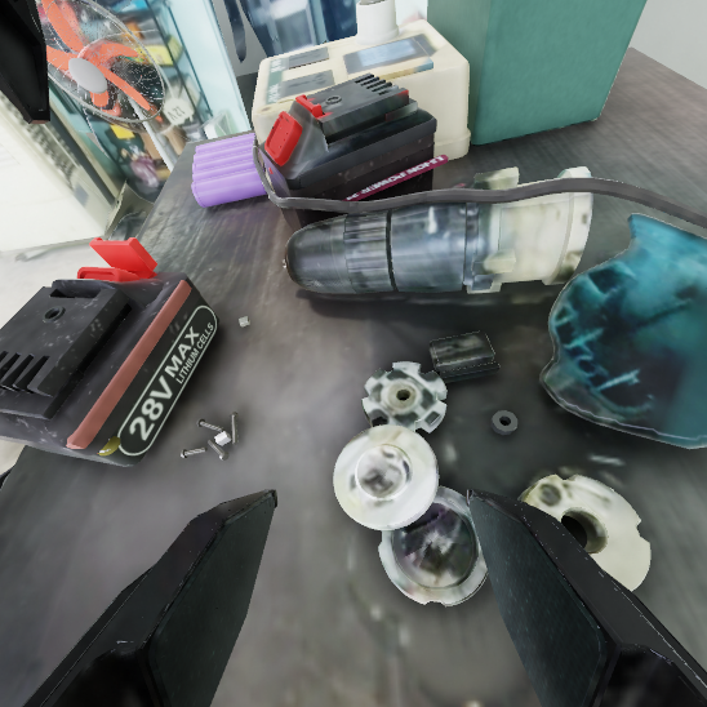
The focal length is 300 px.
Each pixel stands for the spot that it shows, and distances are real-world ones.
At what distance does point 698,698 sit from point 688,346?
0.128m

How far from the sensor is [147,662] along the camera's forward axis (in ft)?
0.112

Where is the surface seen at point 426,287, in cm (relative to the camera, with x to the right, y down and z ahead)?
(4.1, -3.2, 17.6)

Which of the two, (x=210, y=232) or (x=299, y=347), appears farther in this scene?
(x=210, y=232)

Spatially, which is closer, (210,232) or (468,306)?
(468,306)

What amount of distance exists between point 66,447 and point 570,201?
9.40 inches

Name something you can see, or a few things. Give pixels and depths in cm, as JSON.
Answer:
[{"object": "dark cable", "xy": [639, 194], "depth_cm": 13.4}, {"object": "teal plastic housing", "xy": [617, 356], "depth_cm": 12.3}, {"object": "grey cream cylinder", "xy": [536, 248], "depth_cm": 14.9}, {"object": "off-white round disc", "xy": [381, 468], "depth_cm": 11.9}]

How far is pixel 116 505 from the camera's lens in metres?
0.139

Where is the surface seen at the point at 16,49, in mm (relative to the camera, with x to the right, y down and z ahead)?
(-97, -83, 109)

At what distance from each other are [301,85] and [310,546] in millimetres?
340

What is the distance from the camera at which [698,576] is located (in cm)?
8.5

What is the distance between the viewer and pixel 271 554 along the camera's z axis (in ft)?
0.370

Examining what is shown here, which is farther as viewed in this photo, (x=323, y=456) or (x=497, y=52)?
(x=497, y=52)

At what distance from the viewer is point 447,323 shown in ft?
0.584

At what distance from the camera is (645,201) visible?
13.6 cm

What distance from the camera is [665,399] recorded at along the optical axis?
4.22 inches

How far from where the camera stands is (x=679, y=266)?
13.3cm

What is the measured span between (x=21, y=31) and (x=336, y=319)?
14.0 centimetres
